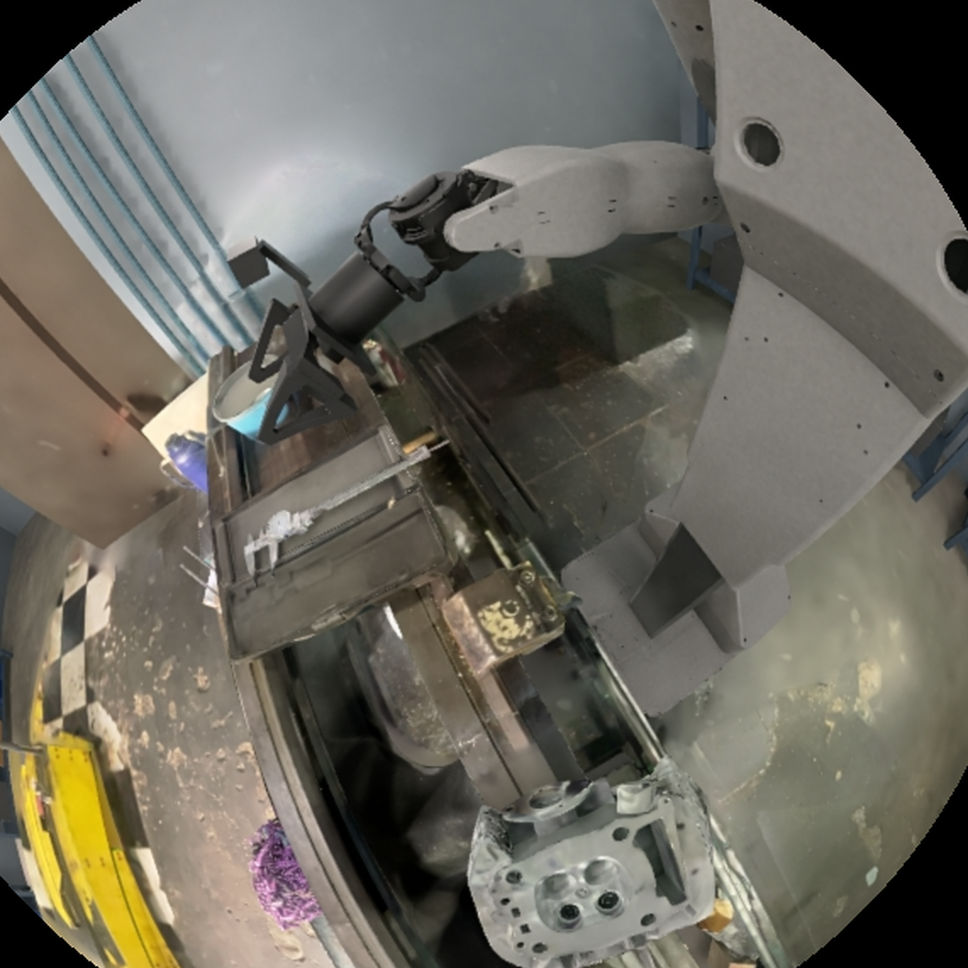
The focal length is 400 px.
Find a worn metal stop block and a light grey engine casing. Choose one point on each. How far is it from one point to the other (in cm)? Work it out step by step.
Worn metal stop block: at (485, 619), depth ≈ 36.9 cm
Light grey engine casing: at (638, 856), depth ≈ 18.0 cm
Gap in the image plane ≈ 16.8 cm
Depth gap = 36.9 - 18.0 = 18.9 cm
Straight-line distance = √(gap in the image plane² + depth gap²) = √(16.8² + 18.9²) = 25.3 cm
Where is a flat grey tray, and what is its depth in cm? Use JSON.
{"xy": [341, 577], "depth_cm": 45.1}
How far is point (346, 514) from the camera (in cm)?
49.2
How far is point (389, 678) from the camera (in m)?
0.847
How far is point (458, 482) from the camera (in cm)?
105.5
